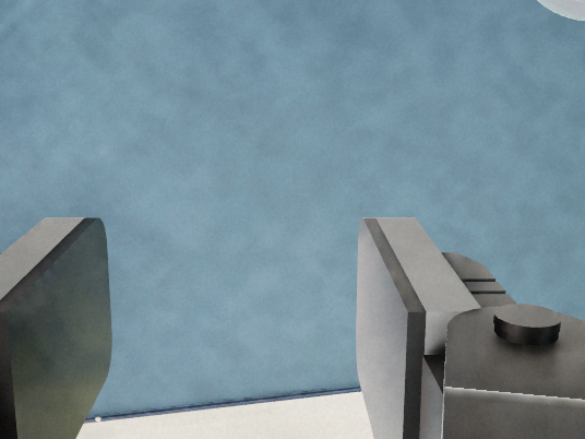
[request] Pixel (508, 118) and pixel (401, 260): which is further from the camera? Tell me briefly.
[reply] Probably pixel (508, 118).
[request] How much distance lies between pixel (508, 118) and pixel (302, 91), point to point? Report lengths in mm. Tell me briefly.
[reply] I'd say 70 millimetres.
[request] What's the depth of pixel (110, 424) in this frame? Report lengths in mm. Tell me briefly.
[reply] I'd estimate 301 millimetres.
[request] Distance of pixel (302, 91) from the lens? Report lengths in mm. Tell me briefly.
[reply] Roughly 272 millimetres.
